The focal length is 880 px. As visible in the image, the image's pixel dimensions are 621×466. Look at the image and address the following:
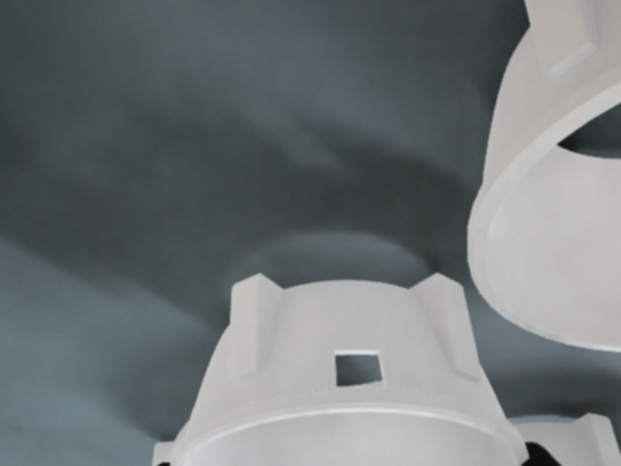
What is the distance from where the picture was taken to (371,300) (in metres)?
0.093

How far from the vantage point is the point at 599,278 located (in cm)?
8.3

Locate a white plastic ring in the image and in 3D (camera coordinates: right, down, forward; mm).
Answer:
(253, 391), at (-6, 16, 86)

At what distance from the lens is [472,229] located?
0.066m

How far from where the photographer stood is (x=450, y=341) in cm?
9.0

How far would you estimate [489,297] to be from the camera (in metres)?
0.073

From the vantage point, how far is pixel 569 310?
80mm

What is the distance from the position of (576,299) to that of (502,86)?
0.022 m

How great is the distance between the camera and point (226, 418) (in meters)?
0.085

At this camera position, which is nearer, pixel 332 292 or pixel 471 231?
pixel 471 231

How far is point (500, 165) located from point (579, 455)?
0.083 meters

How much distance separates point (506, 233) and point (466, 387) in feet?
0.064

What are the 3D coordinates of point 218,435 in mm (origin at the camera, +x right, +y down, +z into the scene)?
(-9, 20, 85)

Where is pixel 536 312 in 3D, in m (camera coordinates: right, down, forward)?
(0.020, 0.007, 0.078)

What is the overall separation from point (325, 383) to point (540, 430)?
62 millimetres

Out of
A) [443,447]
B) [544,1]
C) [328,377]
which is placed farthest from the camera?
[443,447]

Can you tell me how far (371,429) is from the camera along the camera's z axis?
0.115m

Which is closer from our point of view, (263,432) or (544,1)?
(544,1)
